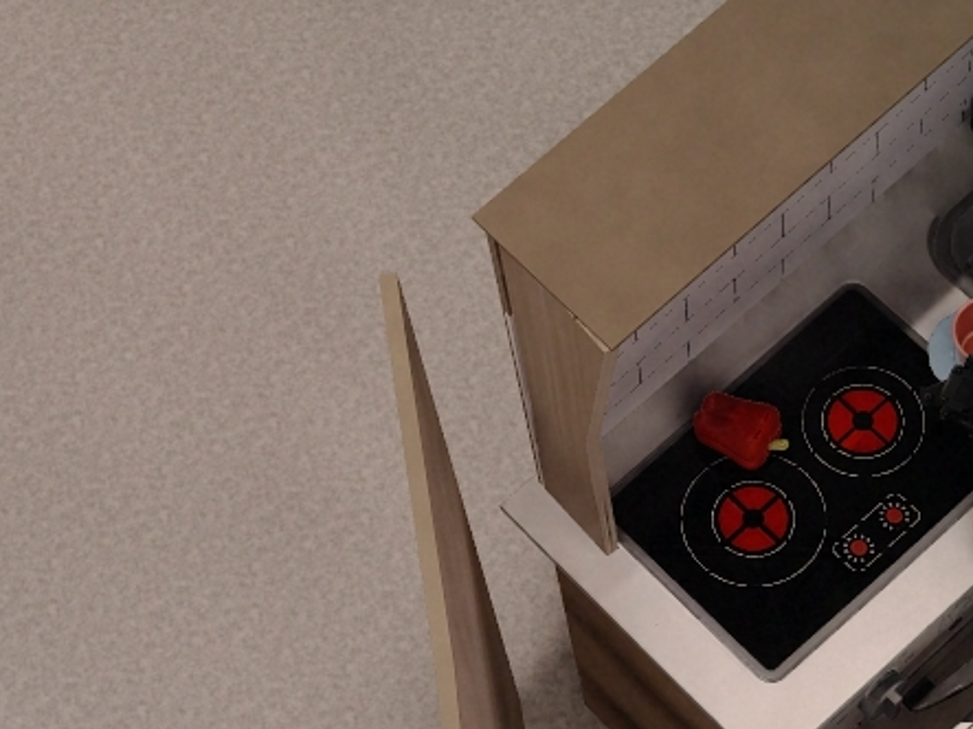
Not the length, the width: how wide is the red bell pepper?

0.05m

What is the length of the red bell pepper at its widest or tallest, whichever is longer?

0.07m

